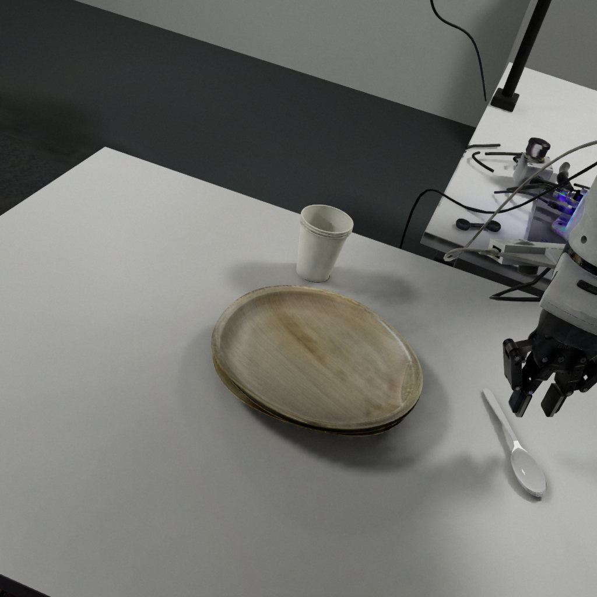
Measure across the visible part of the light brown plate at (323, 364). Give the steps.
Actual span ~ 26.2 cm
Opposite edges: (225, 310), (413, 405)
Span in pixels = sqrt((413 - 225)**2 + (405 - 310)**2) = 211 px
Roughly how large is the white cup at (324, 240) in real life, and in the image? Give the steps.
Actual span ~ 11.4 cm
Opposite edges: (322, 281), (327, 205)
Span in pixels = sqrt((327 - 322)**2 + (281 - 205)**2) = 76 px
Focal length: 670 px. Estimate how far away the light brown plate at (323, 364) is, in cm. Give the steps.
Distance from the camera = focal length * actual span / span in pixels = 670 * 26.2 / 211 = 83.2 cm
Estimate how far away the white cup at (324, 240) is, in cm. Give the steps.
Distance from the camera = focal length * actual span / span in pixels = 670 * 11.4 / 76 = 100.5 cm
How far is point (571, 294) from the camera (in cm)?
62.9
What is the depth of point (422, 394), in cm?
86.9
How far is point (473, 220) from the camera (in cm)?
122.6
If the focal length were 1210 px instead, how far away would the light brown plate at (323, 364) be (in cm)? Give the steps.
Distance from the camera = focal length * actual span / span in pixels = 1210 * 26.2 / 211 = 150.2 cm
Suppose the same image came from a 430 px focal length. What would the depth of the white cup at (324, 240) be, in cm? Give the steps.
Distance from the camera = focal length * actual span / span in pixels = 430 * 11.4 / 76 = 64.5 cm
